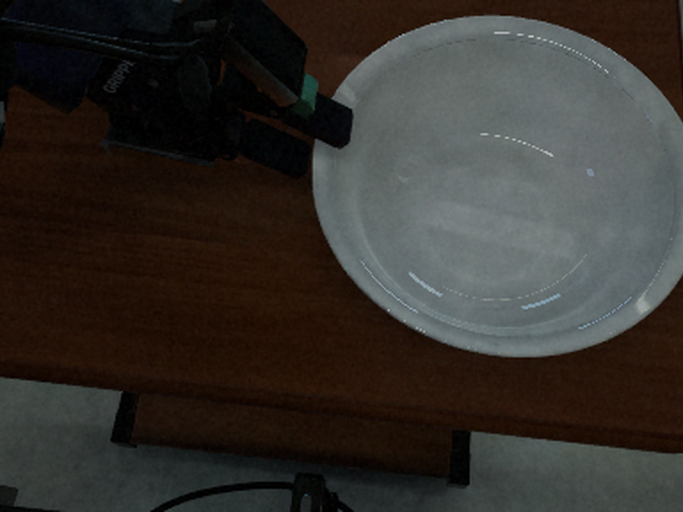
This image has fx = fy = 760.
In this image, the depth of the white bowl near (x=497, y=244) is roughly 466 mm.
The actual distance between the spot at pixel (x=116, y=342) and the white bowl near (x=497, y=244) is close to 236 mm.
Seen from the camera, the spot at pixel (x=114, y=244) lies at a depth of 473 mm.
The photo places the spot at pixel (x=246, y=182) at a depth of 489 mm.
